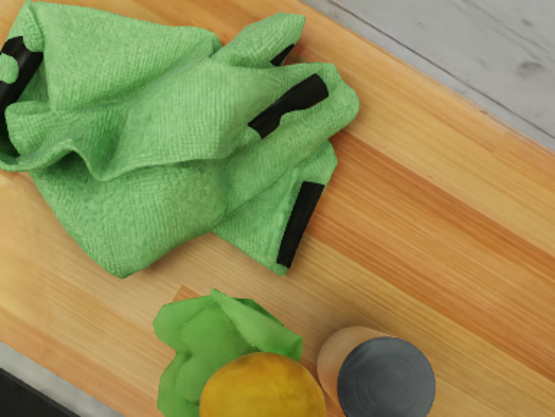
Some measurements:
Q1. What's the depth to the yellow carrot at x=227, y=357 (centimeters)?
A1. Its depth is about 19.6cm.

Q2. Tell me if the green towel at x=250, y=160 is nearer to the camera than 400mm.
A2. yes

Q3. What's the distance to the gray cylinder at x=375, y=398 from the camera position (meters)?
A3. Maybe 0.232m.

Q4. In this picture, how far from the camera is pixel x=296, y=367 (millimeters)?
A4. 175mm or so.

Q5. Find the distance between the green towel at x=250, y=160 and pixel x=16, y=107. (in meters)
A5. Roughly 0.121m in a straight line.

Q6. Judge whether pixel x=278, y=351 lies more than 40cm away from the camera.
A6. no

